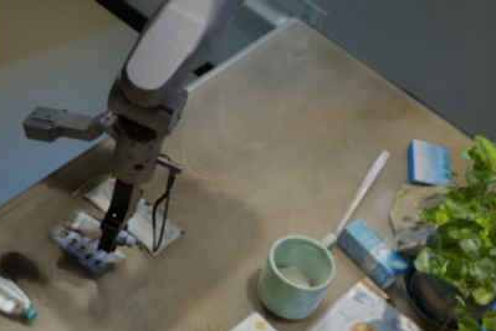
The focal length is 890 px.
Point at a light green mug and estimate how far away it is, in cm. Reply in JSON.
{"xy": [300, 280], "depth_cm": 136.3}
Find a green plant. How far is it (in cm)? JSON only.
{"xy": [460, 273], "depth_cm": 123.8}
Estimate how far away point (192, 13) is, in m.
1.03
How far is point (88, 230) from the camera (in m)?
1.25
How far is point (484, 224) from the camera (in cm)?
124.1
